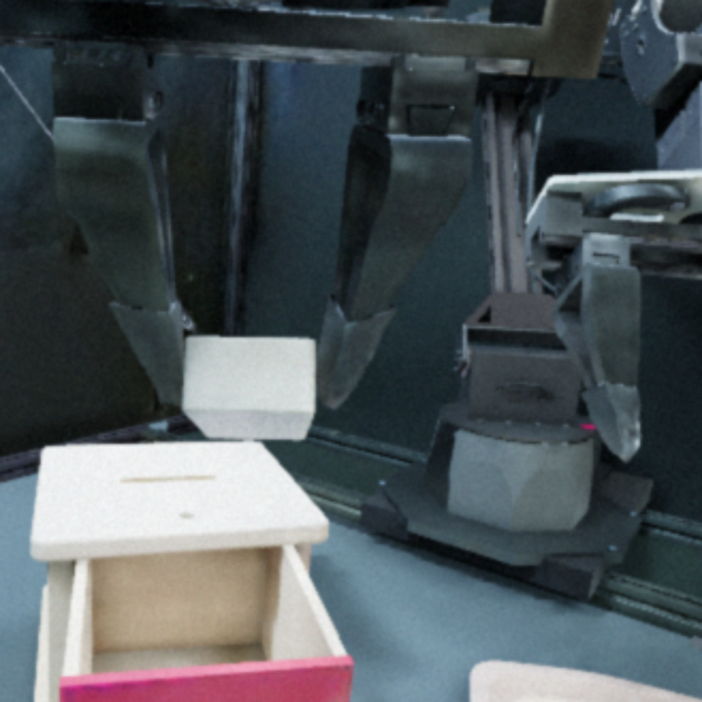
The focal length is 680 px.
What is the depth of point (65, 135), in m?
0.148
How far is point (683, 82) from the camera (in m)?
0.313
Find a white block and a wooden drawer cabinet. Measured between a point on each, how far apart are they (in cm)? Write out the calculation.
White block: at (274, 408), depth ≈ 18.6 cm
Wooden drawer cabinet: at (186, 656), depth ≈ 38.8 cm
Gap across the image ≈ 15.6 cm
Depth gap = 38.8 - 18.6 = 20.2 cm
Straight-line distance = sqrt(gap across the image^2 + depth gap^2) = sqrt(15.6^2 + 20.2^2) = 25.5 cm
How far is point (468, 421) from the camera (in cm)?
56.4
